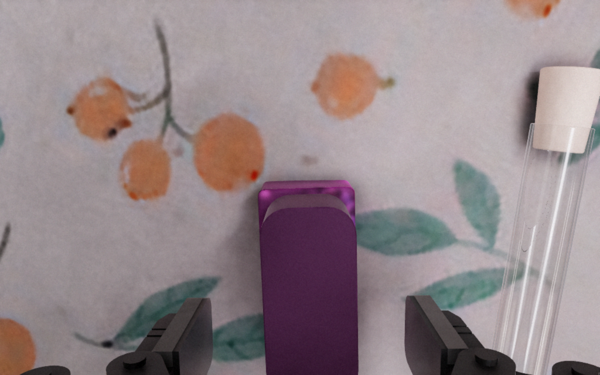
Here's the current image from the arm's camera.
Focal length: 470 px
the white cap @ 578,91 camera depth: 150 millimeters.
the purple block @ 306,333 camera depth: 141 millimeters.
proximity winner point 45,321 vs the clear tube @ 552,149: The clear tube @ 552,149.
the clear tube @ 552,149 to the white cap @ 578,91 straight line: 20 millimeters.
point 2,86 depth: 170 millimeters.
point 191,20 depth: 163 millimeters.
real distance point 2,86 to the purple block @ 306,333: 139 millimeters.
